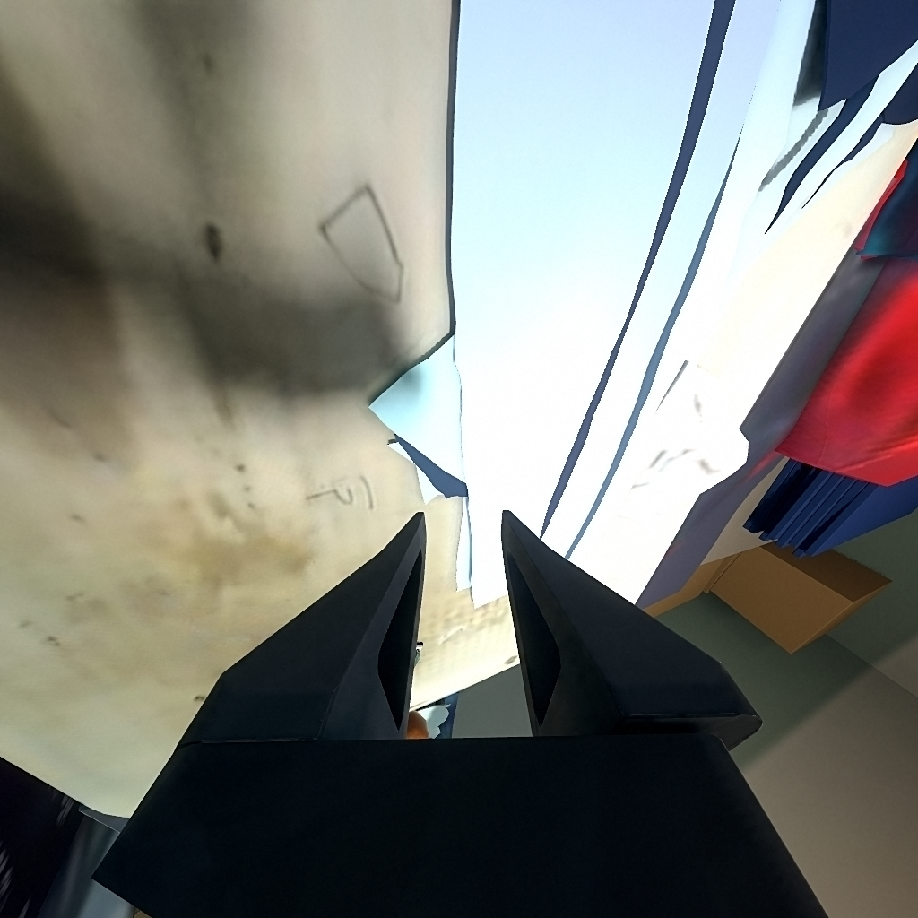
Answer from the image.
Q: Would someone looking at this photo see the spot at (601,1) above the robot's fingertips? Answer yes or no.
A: Yes.
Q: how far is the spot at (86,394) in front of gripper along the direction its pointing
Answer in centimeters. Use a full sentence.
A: Looking down the gripper's axis, the fingertips are behind the spot at (86,394) by 4.3 cm.
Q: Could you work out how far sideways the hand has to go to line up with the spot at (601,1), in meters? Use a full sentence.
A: To line the gripper up with the spot at (601,1), it needs to move 0.061 m to the right.
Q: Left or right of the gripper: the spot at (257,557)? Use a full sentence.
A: Relative to the gripper, the spot at (257,557) is on the left.
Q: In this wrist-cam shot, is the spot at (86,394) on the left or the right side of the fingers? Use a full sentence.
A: From the hand's current position, the spot at (86,394) is to the left.
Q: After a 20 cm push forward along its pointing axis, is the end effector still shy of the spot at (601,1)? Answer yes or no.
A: No
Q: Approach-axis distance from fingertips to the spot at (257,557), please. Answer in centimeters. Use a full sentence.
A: The along-axis distance from the fingertips to the spot at (257,557) works out to 5.4 cm.
